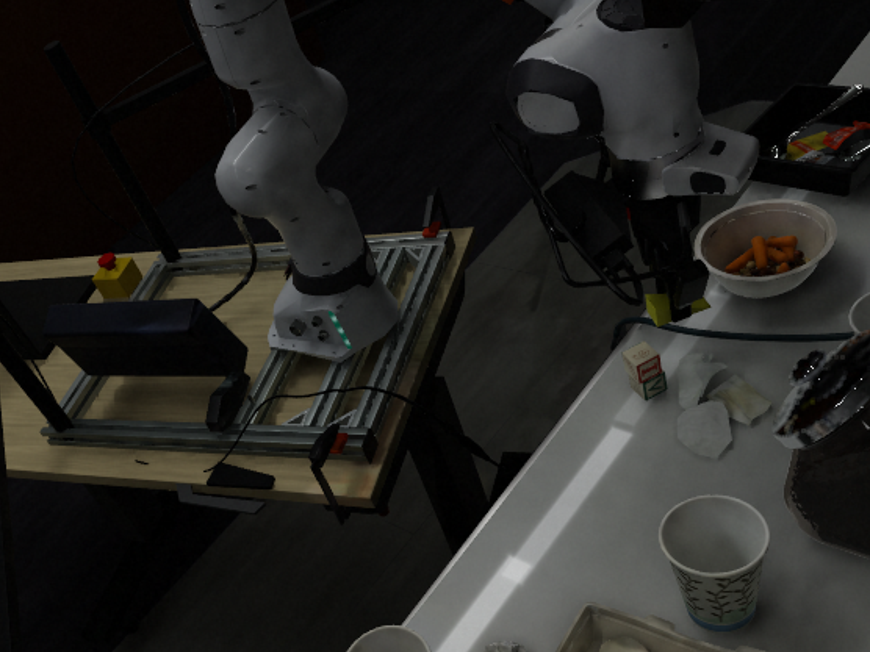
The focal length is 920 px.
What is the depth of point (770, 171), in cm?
123.7
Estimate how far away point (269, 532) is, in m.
2.370
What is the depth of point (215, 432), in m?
1.439
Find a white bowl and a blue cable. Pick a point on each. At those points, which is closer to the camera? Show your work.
White bowl: pixel (790, 221), depth ≈ 114.7 cm
Blue cable: pixel (837, 336), depth ≈ 99.6 cm
Comparison: 99.6 < 114.7
Closer to the camera: blue cable
